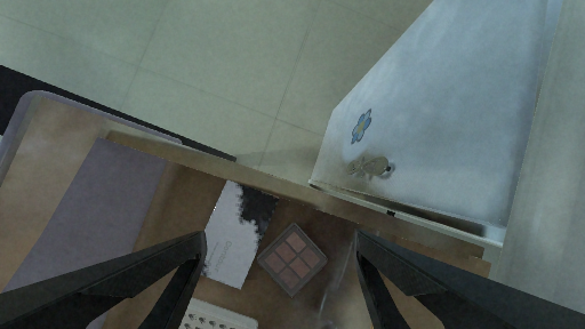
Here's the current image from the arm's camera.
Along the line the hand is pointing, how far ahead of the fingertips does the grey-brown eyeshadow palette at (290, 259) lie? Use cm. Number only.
8.3
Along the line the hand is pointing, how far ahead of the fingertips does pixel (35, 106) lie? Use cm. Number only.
0.8
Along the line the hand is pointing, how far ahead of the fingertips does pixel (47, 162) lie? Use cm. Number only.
1.3
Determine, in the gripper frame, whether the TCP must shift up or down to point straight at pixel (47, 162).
up
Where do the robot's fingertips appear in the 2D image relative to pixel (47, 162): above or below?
below
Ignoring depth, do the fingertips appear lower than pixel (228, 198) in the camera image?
yes
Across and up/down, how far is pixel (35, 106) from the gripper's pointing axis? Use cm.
left: 12.1; up: 7.2
